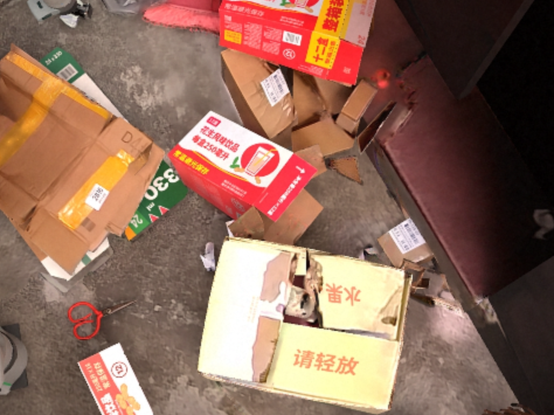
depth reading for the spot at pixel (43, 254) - 2.71 m
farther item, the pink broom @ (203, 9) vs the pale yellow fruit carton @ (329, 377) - The pink broom
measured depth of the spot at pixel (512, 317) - 2.48 m
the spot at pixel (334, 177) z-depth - 2.86 m
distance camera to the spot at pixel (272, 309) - 2.45 m
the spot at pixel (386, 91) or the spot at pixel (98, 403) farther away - The spot at pixel (386, 91)
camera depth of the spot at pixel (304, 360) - 2.43 m
